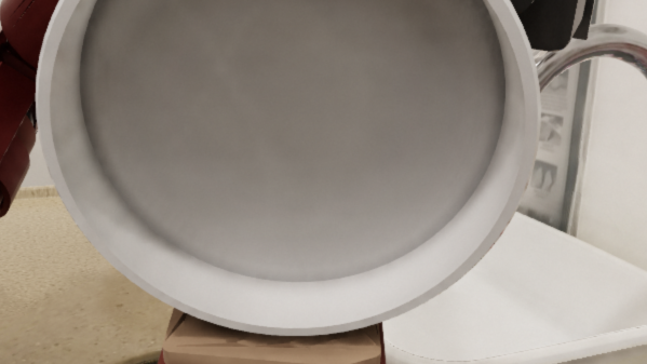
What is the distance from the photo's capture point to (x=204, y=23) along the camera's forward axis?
0.065 meters

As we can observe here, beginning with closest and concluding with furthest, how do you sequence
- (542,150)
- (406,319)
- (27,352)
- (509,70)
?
(509,70)
(27,352)
(406,319)
(542,150)

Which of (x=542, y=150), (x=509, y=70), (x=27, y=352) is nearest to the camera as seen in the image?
(x=509, y=70)

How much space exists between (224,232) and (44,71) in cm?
2.5

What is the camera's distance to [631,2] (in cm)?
55.0

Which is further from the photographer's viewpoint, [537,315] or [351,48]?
[537,315]

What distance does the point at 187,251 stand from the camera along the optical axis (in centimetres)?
7.7

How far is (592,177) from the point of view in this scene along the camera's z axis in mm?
601

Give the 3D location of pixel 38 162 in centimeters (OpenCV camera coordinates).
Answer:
(-52.1, -3.5, 130.8)

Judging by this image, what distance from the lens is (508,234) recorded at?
0.664 metres

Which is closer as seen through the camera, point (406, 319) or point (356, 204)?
point (356, 204)

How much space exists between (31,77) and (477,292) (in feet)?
1.345

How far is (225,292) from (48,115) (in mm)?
26

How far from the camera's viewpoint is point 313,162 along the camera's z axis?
0.072 m

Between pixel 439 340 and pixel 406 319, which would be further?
pixel 406 319

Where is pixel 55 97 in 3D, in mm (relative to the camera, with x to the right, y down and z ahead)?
(-23, -7, 62)

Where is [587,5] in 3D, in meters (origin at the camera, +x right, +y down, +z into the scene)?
(0.049, -0.033, 0.134)

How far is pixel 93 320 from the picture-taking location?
57.7 cm

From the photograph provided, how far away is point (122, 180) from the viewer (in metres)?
0.073

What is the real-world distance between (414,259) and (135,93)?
0.033m

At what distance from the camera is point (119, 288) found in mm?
639

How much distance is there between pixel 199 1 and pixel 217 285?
1.15 inches
